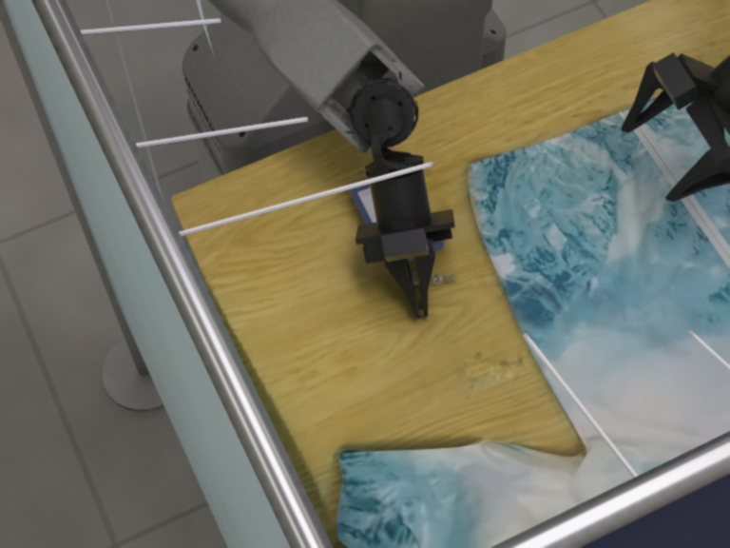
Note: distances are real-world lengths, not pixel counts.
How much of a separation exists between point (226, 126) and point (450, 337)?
734mm

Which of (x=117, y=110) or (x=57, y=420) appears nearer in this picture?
(x=117, y=110)

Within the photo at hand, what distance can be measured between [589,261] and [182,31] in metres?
1.345

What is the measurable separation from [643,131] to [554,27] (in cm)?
107.6

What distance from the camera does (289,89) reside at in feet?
6.602

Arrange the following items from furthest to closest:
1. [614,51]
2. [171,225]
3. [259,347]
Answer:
[614,51] > [259,347] > [171,225]

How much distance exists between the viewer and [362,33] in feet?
4.519

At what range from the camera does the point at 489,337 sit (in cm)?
144.4

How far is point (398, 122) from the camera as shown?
1.363 m

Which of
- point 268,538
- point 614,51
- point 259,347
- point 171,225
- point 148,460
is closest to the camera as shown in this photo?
point 171,225

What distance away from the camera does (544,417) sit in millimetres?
1398

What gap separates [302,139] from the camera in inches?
81.99

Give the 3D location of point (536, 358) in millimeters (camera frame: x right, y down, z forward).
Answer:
(178, 87, 1425)

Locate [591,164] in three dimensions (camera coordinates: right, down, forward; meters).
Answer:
(0.254, -0.123, 1.540)

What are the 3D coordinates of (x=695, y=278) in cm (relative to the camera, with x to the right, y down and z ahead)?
(35.3, 0.5, 146.6)

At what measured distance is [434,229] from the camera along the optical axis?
1393mm

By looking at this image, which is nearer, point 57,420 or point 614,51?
point 614,51

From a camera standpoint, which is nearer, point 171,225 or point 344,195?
point 171,225

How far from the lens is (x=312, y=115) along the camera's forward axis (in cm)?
205.4

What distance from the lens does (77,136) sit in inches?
43.85

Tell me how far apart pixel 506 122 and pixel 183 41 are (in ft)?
3.809

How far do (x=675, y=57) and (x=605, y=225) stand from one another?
0.284 metres

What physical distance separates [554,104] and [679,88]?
1.155 ft
